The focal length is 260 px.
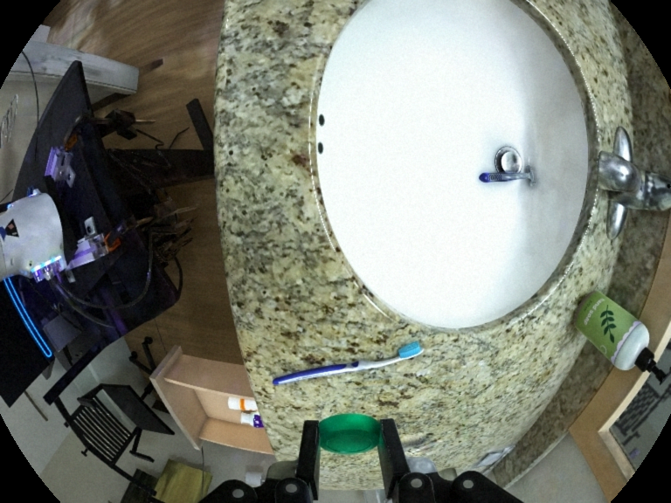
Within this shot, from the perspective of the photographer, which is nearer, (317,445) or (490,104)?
(317,445)

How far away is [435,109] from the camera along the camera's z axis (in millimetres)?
299

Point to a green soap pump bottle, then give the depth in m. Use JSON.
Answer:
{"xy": [599, 322], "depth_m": 0.200}

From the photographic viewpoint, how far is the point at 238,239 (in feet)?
0.766

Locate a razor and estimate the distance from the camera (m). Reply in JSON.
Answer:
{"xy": [489, 175], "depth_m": 0.330}

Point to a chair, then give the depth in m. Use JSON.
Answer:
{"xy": [134, 410], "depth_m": 1.024}

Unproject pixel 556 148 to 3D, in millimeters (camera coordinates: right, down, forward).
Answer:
(343, -160, 269)

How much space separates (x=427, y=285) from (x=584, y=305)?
25.0 cm

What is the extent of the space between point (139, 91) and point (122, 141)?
0.285m

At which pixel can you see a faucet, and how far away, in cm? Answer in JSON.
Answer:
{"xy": [612, 168], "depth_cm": 12.5}

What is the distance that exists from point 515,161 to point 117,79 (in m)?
1.531

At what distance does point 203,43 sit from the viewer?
0.798 metres

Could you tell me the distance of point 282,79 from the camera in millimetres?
184

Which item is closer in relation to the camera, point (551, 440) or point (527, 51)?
point (527, 51)

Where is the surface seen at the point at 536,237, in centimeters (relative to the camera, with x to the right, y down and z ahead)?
(31.2, -2.2, 31.2)

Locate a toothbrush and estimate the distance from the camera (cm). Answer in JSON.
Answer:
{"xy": [358, 365], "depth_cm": 26.7}

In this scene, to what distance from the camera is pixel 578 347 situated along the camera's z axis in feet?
0.910

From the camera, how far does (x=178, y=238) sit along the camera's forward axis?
52.7cm

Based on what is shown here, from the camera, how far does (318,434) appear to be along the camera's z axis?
0.093 meters

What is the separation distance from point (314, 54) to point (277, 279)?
21.3 cm

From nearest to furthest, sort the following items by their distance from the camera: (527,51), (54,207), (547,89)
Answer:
(527,51) → (547,89) → (54,207)

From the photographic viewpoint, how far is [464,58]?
0.258 meters
